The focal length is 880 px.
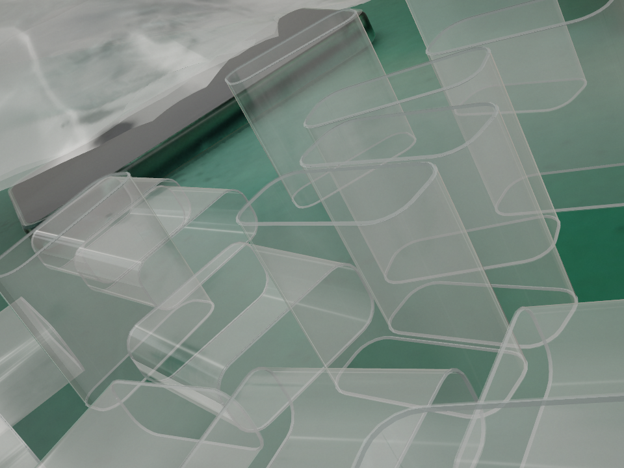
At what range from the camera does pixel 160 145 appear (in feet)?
1.111

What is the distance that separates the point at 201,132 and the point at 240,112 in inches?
0.68

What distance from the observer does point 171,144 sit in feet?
1.113

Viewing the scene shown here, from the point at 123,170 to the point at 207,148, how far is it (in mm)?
34

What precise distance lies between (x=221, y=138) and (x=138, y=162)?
0.034 m

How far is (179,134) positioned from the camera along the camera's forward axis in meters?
0.340

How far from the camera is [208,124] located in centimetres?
34.3

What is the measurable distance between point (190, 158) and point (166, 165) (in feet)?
0.033

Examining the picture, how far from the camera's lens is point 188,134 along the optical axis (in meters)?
0.341

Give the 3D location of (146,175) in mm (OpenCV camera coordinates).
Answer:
(-64, -23, 338)

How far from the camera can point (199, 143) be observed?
0.344 meters

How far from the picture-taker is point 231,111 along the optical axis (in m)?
0.345

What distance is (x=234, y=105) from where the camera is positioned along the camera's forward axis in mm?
345

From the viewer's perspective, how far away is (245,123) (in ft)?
1.146

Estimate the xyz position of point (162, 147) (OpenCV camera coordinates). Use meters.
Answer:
(-0.058, -0.033, 0.338)

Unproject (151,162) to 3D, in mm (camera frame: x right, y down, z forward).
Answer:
(-62, -28, 338)

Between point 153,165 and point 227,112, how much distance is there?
0.036 metres
